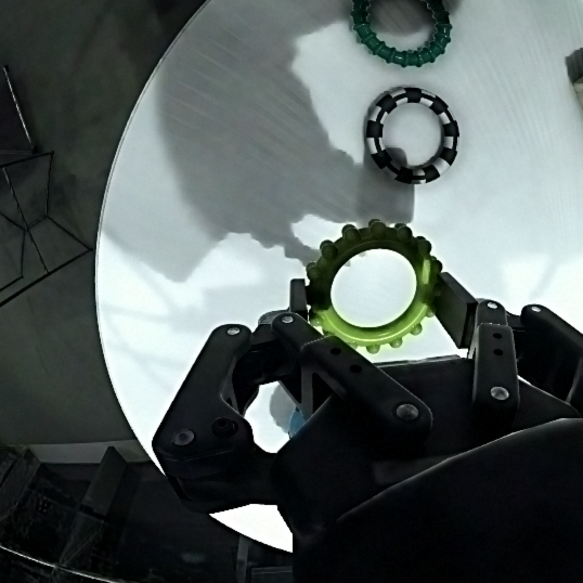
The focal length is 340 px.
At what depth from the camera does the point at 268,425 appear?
292 mm

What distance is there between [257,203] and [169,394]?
0.593 feet

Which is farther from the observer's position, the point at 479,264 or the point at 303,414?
the point at 479,264

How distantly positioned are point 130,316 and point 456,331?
22.1 centimetres

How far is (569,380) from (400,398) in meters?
0.08

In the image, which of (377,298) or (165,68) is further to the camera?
(377,298)

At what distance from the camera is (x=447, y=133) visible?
0.18 metres

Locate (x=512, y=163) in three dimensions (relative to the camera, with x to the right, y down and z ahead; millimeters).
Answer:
(153, -89, 193)

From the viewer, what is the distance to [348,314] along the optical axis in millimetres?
243

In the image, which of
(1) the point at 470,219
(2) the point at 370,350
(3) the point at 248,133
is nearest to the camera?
(2) the point at 370,350

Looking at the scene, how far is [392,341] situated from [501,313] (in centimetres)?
6.3

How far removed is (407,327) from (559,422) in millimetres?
127

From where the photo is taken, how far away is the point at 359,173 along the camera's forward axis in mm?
200

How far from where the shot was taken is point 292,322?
11.7 centimetres

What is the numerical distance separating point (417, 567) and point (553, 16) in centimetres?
31.2

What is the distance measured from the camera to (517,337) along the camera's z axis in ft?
0.36

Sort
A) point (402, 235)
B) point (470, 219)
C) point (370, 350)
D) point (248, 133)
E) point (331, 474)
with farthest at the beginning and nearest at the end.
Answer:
point (470, 219) > point (248, 133) > point (370, 350) > point (402, 235) > point (331, 474)

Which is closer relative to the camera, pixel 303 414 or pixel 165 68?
pixel 303 414

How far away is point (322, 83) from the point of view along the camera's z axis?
0.18m

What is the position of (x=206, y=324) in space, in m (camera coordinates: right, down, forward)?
(-0.062, 0.024, 0.245)

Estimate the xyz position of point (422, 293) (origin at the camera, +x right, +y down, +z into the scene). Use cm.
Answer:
(6.2, 0.1, 15.6)

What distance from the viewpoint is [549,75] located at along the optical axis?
0.16 metres

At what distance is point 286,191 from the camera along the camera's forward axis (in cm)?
20.5
